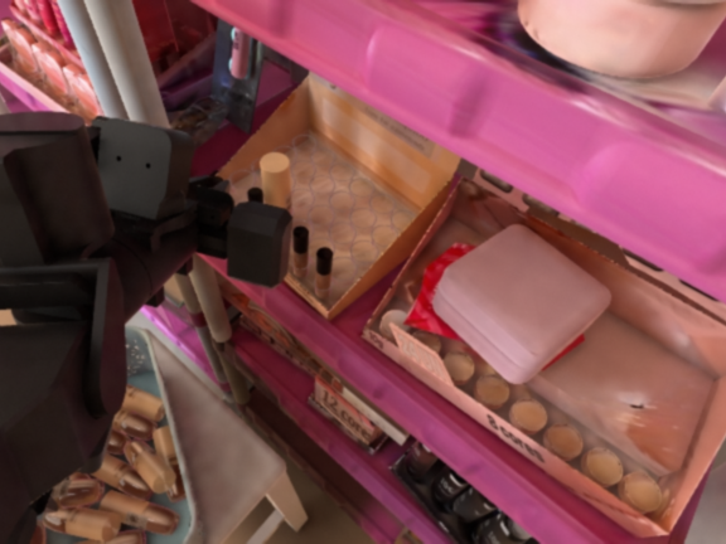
For the spot at pixel column 327, row 256 and the pale pink case at column 488, row 305, which is farther from the camera? Use a full sentence.

Of the spot at pixel column 327, row 256 and the pale pink case at column 488, row 305, the one with the larger depth is the spot at pixel column 327, row 256.

What is the range offset of the spot at pixel column 81, row 120 behind the spot at pixel column 550, row 47? Use a full sentence.

The spot at pixel column 81, row 120 sits deeper in the scene than the spot at pixel column 550, row 47, by 2.4 in.

Could you work out the distance between the spot at pixel column 523, row 267 and the pale pink case at column 488, row 305? Use a full sentence.

The spot at pixel column 523, row 267 and the pale pink case at column 488, row 305 are 2.0 in apart.

Any idea how far the spot at pixel column 327, row 256 is from the spot at pixel column 81, row 120? Reply in plain English.

Straight-line distance, the spot at pixel column 327, row 256 to the spot at pixel column 81, row 120: 8.7 in.

